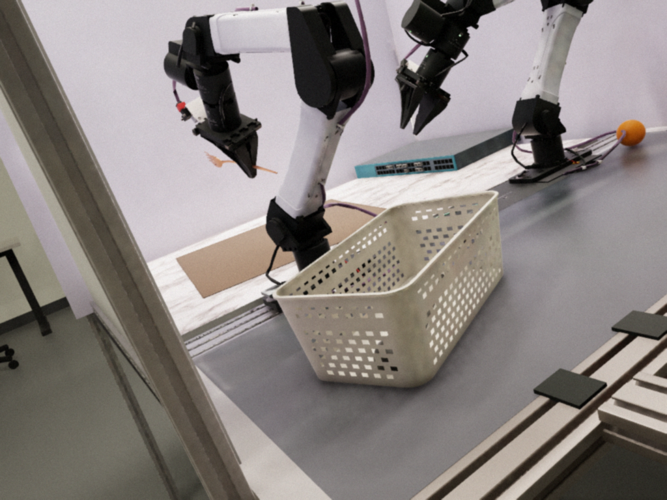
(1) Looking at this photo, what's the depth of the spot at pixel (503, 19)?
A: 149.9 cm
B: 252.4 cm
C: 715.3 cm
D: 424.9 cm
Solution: A
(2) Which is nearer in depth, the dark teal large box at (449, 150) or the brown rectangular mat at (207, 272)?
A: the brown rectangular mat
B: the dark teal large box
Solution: A
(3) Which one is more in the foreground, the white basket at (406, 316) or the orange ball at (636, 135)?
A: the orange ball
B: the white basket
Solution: B
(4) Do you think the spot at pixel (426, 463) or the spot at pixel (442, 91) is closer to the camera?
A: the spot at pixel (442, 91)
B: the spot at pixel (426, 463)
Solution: B
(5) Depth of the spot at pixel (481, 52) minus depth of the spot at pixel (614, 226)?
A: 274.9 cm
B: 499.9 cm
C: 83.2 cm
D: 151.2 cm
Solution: C
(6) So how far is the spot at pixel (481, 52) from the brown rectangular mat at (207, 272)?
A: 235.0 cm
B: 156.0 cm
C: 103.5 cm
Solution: C
